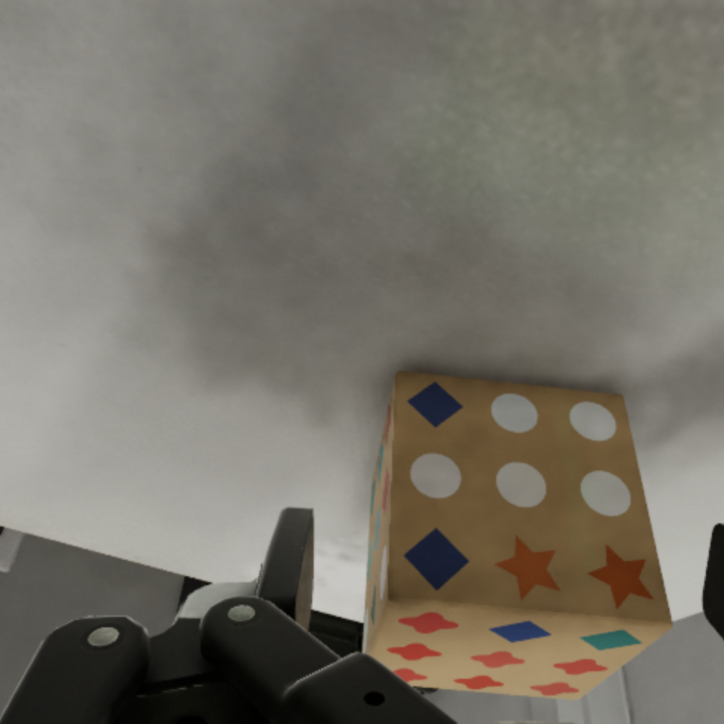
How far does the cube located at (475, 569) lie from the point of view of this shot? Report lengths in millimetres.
143 mm.

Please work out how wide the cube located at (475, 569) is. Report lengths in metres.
0.067 m.

